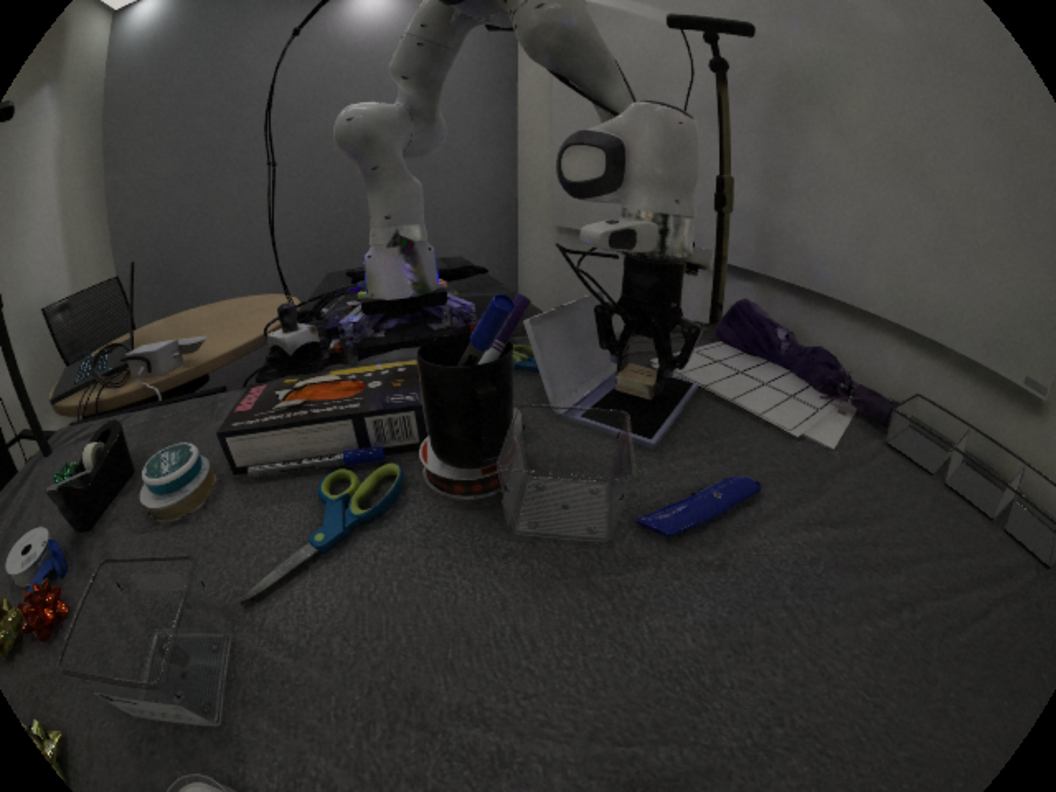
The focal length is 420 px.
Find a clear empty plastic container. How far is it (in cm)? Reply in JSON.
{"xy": [565, 452], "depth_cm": 38.6}
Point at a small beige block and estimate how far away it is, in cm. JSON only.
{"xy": [642, 378], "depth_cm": 51.7}
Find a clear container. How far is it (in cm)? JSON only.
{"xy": [127, 617], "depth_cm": 17.1}
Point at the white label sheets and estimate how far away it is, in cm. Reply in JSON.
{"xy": [784, 408], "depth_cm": 51.1}
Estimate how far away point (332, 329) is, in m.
0.76
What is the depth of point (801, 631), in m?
0.23
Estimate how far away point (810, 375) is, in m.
0.57
